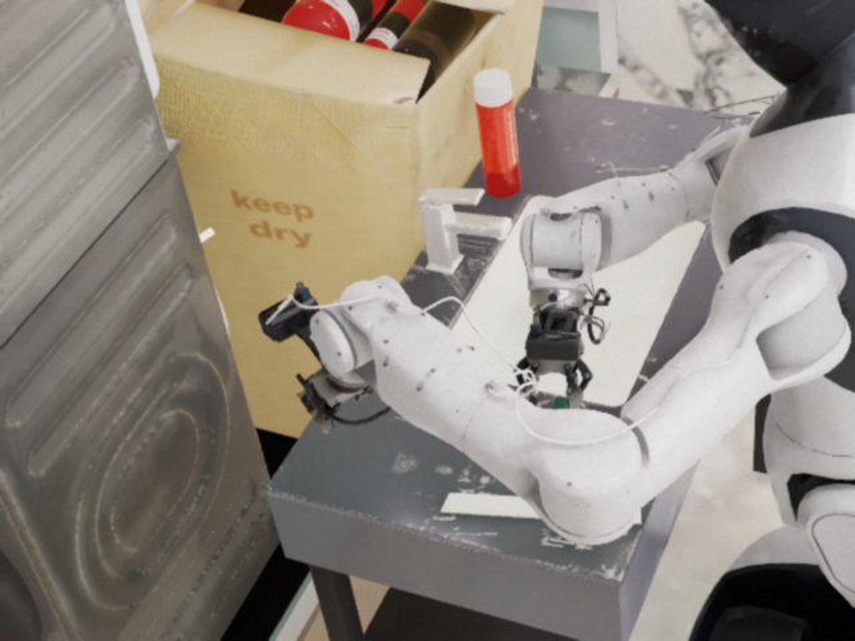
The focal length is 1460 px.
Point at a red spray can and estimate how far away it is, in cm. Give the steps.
Pixel: (505, 167)
Endpoints: (481, 149), (516, 145)
Size in the image = √((516 − 481)² + (149 − 145)²) = 35 px
Physical size ≈ 5.8 cm
Distance from the camera = focal length × physical size / size in the image = 1460 × 5.8 / 35 = 241.9 cm
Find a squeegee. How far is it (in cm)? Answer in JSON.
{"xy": [484, 509], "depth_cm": 190.8}
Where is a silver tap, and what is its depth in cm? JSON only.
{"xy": [450, 223], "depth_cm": 222.4}
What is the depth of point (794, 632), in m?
2.449
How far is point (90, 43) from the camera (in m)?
1.853
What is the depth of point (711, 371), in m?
1.449
